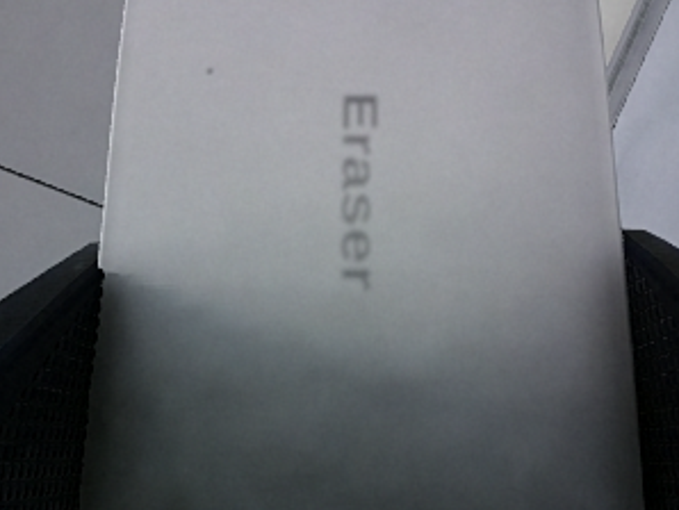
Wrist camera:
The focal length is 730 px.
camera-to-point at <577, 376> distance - 78 mm
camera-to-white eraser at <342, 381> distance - 77 mm
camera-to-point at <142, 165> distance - 85 mm
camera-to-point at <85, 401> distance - 80 mm
